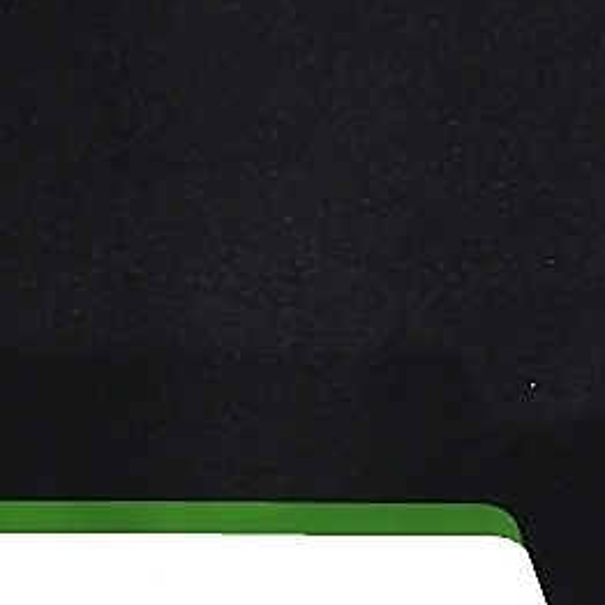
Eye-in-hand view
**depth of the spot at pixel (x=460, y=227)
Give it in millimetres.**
Around 132 millimetres.

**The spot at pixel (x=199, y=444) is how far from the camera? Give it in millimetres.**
Approximately 139 millimetres.

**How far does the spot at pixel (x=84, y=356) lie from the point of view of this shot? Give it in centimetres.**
Roughly 13.4 centimetres from the viewpoint.

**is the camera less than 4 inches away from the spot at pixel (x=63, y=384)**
nope

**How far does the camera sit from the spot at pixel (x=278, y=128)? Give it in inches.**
The depth is 4.9 inches.

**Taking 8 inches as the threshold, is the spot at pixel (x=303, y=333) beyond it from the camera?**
nope

